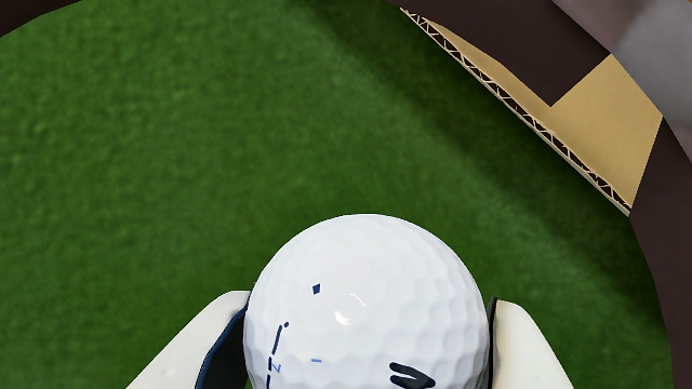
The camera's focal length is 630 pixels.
**So how much further back is the surface at (463, 141) than the surface at (266, 362), then, in centimeters? Roughly is fine. Use a full sentence.**
With the surface at (266, 362) set to zero depth, the surface at (463, 141) sits at 10 centimetres.

**Does the gap between the lens and the surface at (12, 339) exceed 10 centimetres? Return a boolean.**
True

**Find the real distance, not the image one, between the surface at (521, 240) and the surface at (386, 105). Use centimeters. Roughly is fine. Reply in plain English.**
Straight-line distance, the surface at (521, 240) to the surface at (386, 105): 6 centimetres.

**Estimate the distance that separates the surface at (266, 362) and the surface at (198, 306). Use centimeters. Roughly is fine. Use a full sentence.**
The real-world distance between the surface at (266, 362) and the surface at (198, 306) is approximately 10 centimetres.

**Is the surface at (386, 105) nearer the camera than the surface at (347, 385) is? Return a boolean.**
False

